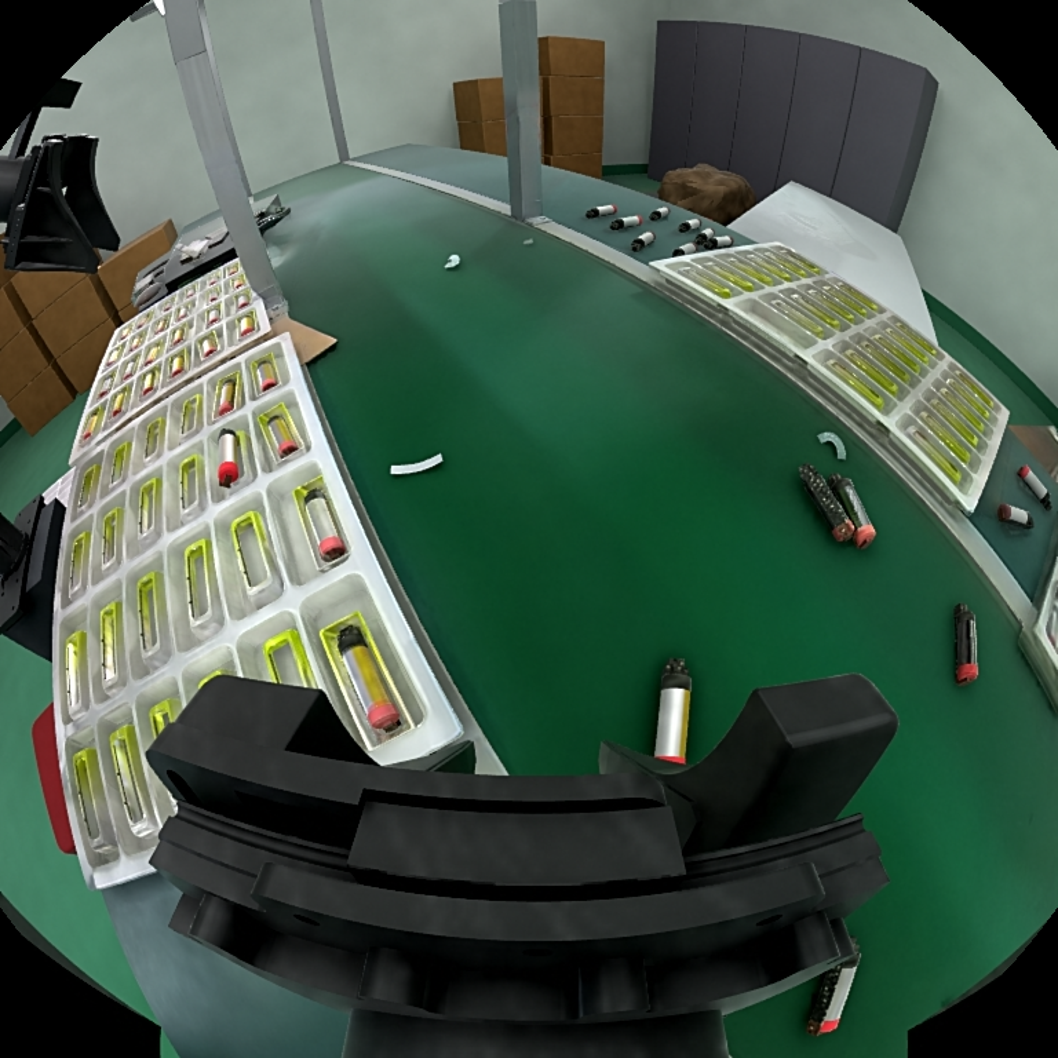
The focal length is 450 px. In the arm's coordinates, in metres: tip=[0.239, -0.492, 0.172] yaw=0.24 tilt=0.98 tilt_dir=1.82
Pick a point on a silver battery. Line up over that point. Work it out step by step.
Silver battery: at (678, 719)
Spot straight below the gripper: (539, 763)
Gap right in the image ≈ 0.072 m
Gap up in the image ≈ 0.018 m
Image right, in the arm's axes = (cos(yaw), sin(yaw)) = (cos(0.24), sin(0.24)) = (0.971, 0.238)
Image up, in the arm's axes = (-sin(yaw), cos(yaw)) = (-0.238, 0.971)
Move = gap right × image right + gap up × image up = 0.072 × (0.971, 0.238) + 0.018 × (-0.238, 0.971) = (0.066, 0.035) m
Target = tip + move = (0.239, -0.492) + (0.066, 0.035) = (0.305, -0.457) m
Length of the move = √(0.066² + 0.035²) = 0.075 m
Lined up before the move (within 0.02 m)? 0.075 ≥ 0.02, so no
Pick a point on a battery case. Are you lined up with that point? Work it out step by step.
Battery case: at (284, 452)
Spot straight below the gripper: (539, 763)
Gap right in the image ≈ -0.201 m
Gap up in the image ≈ 0.209 m
Image right, in the arm's axes = (cos(yaw), sin(yaw)) = (cos(0.24), sin(0.24)) = (0.971, 0.238)
Image up, in the arm's axes = (-sin(yaw), cos(yaw)) = (-0.238, 0.971)
Move = gap right × image right + gap up × image up = -0.201 × (0.971, 0.238) + 0.209 × (-0.238, 0.971) = (-0.245, 0.155) m
Target = tip + move = (0.239, -0.492) + (-0.245, 0.155) = (-0.006, -0.337) m
Length of the move = √((-0.245)² + 0.155²) = 0.290 m
Lined up (within 0.02 m)? 0.290 ≥ 0.02, so no
